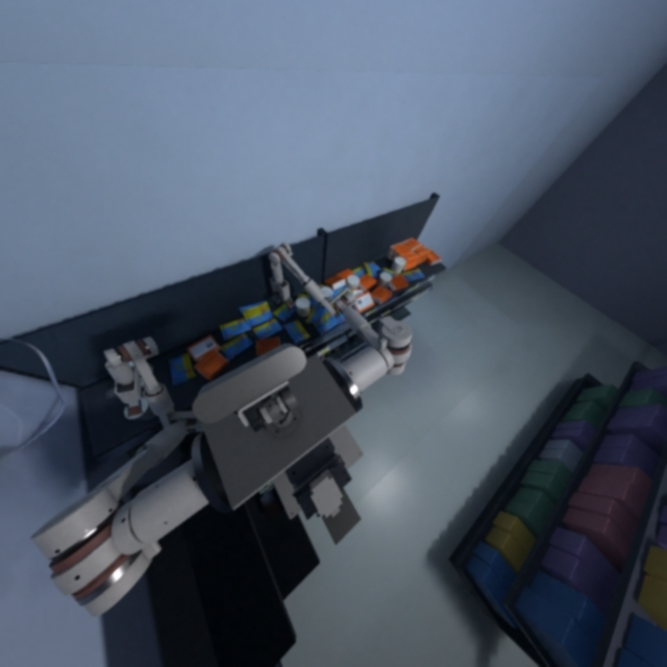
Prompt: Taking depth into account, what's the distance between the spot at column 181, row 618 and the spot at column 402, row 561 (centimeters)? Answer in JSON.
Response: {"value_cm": 133.0}

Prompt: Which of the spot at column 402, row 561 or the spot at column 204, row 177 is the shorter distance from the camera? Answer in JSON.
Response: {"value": "spot at column 204, row 177"}

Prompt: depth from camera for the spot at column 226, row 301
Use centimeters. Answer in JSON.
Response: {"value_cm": 89.9}

